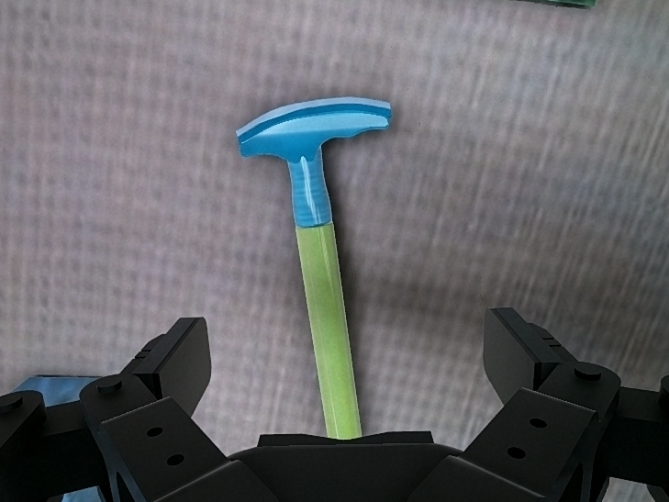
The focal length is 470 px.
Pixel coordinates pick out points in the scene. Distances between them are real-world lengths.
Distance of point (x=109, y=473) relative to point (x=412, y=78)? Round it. 20 cm
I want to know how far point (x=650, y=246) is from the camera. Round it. 24 cm
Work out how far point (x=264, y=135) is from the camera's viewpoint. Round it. 21 cm
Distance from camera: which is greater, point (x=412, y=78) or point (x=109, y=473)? point (x=412, y=78)
